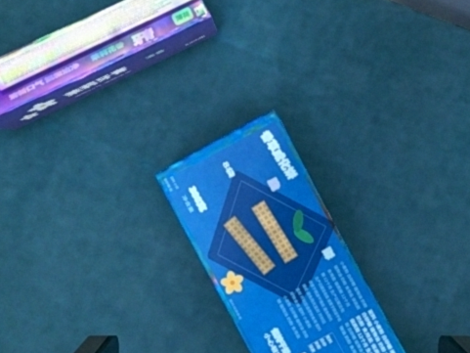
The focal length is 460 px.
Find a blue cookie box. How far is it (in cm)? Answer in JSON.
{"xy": [247, 230], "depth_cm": 33.0}
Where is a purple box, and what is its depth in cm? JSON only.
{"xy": [127, 34], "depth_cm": 33.0}
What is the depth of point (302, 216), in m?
0.33
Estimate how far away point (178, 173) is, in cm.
33.1
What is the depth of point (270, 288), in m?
0.33
